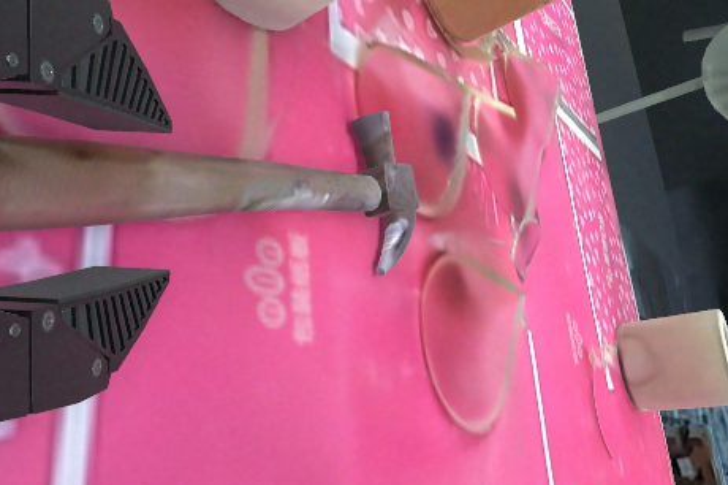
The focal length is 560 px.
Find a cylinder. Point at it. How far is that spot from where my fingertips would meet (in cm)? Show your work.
Where the fingertips would meet: at (136, 200), depth ≈ 20.0 cm
Cylinder: at (692, 346), depth ≈ 71.9 cm
Ahead = object depth - fingertip depth = 71.9 - 20.0 = 51.9 cm
Right of the fingertips ≈ 48.9 cm
Down from the fingertips ≈ 13.8 cm
Distance = sqrt(ahead^2 + right^2 + down^2) = sqrt(51.9^2 + 48.9^2 + 13.8^2) = 72.6 cm
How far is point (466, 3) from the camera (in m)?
0.50
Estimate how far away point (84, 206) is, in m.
0.19
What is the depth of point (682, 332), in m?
0.73
